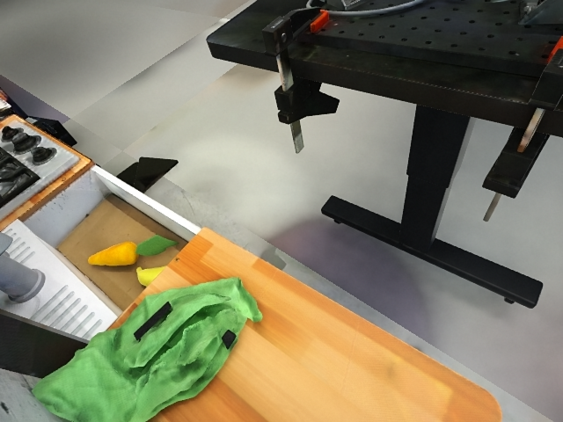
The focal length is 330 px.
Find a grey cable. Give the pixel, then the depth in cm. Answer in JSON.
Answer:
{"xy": [351, 15], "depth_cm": 39.6}

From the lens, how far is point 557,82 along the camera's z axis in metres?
0.225

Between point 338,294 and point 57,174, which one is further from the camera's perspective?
point 338,294

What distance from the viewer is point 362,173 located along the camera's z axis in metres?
1.241

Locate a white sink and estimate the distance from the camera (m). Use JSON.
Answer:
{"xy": [47, 258], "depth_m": 0.502}

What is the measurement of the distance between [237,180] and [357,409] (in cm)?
111.4

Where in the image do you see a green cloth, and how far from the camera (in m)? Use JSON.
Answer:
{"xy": [150, 378], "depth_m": 0.331}

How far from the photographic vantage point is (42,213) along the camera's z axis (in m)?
0.603

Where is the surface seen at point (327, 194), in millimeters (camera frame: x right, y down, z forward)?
(172, -61, 1211)

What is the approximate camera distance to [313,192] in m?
1.229

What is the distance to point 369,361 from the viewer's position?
33.0 centimetres

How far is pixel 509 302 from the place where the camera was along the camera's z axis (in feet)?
2.727

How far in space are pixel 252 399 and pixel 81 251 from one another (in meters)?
0.485

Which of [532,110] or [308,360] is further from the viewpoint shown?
[308,360]

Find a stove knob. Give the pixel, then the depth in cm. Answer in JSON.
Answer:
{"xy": [26, 141], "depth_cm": 67.4}

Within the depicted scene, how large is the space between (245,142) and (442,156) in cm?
102.0

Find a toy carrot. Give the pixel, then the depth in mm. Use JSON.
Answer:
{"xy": [122, 251], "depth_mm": 555}

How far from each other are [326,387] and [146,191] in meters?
1.287

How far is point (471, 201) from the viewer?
1.077 metres

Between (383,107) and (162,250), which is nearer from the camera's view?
(162,250)

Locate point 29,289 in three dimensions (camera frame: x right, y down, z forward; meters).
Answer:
(-0.353, 0.110, 0.456)

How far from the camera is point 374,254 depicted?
1.028 m
